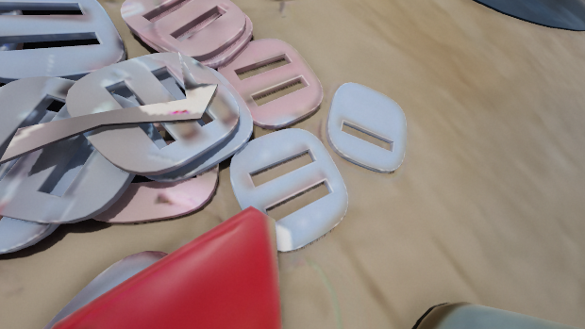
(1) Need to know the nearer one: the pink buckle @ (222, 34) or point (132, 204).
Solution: point (132, 204)
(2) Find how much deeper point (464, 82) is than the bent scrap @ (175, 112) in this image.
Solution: roughly 71 mm
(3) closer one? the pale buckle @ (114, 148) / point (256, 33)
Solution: the pale buckle @ (114, 148)
